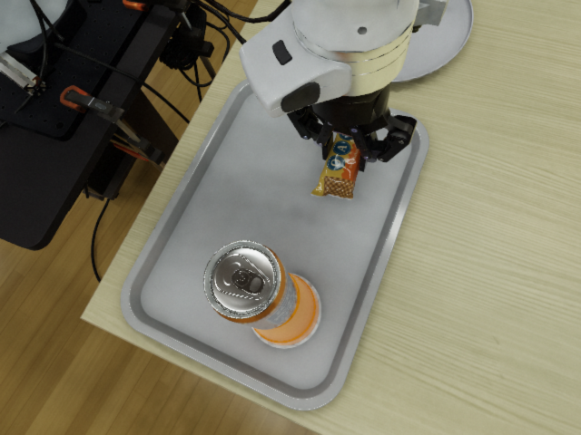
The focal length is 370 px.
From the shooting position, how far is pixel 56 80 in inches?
20.94

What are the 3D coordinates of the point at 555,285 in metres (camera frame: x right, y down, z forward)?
(0.317, 0.081, 0.442)

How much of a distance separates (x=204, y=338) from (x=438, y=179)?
37.2cm

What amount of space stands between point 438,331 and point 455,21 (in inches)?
18.86

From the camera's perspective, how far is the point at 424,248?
47.4 centimetres

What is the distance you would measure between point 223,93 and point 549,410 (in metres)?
0.596

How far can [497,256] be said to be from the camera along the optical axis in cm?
46.1

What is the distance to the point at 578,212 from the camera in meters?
0.468

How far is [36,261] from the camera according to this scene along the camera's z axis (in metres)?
1.334

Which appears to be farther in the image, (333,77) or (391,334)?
(391,334)

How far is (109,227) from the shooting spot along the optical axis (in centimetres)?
134.4

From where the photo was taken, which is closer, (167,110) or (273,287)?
(273,287)

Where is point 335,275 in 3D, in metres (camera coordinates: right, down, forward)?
(0.057, 0.075, 0.471)

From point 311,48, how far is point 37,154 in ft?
1.441

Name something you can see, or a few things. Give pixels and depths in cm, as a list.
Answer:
- orange soda can [241,294]: 25.1 cm

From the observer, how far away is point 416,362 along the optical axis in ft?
1.413

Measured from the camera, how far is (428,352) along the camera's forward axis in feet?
1.421

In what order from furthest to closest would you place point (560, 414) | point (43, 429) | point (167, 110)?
point (167, 110)
point (43, 429)
point (560, 414)
